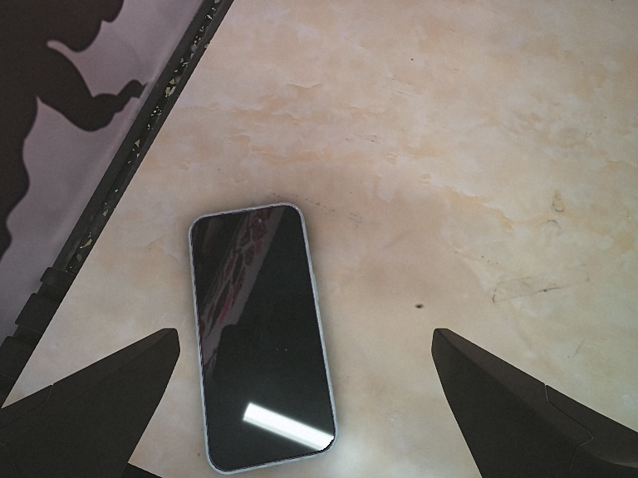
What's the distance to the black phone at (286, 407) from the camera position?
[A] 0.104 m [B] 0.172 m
B
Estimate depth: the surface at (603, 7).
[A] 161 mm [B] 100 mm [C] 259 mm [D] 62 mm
C
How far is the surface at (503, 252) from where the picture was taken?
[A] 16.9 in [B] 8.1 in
B
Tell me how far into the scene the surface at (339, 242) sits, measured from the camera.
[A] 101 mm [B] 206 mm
B
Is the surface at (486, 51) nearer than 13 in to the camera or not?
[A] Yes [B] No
A
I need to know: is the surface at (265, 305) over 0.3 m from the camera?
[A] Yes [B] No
B
